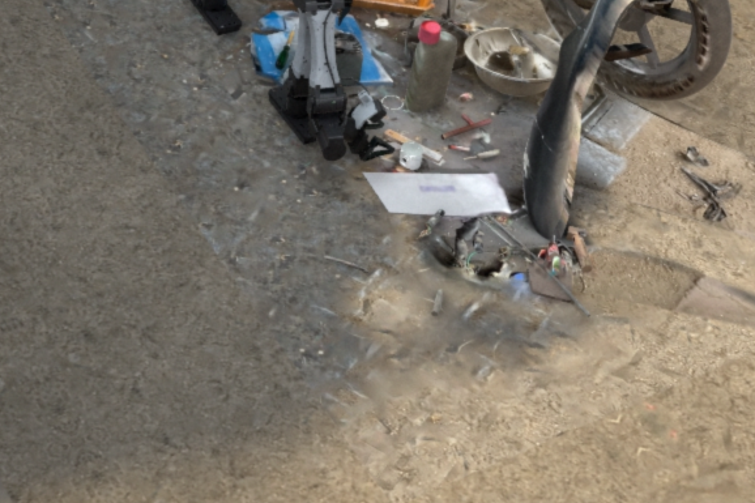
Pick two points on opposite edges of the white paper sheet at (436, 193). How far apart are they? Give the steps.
Real size: about 31.5 cm
Opposite edges: (376, 193), (505, 195)
Apparent size = sqrt((505 - 376)^2 + (195 - 193)^2) = 129 px
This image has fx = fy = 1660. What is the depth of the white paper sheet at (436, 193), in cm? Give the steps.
Distance from the camera = focal length * real size / apparent size = 1660 * 31.5 / 129 = 405.3 cm
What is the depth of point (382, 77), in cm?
426.7
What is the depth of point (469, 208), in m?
3.967
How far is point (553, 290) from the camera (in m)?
3.795
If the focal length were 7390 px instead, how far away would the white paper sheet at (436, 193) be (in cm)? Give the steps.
Distance from the camera = focal length * real size / apparent size = 7390 * 31.5 / 129 = 1804.5 cm
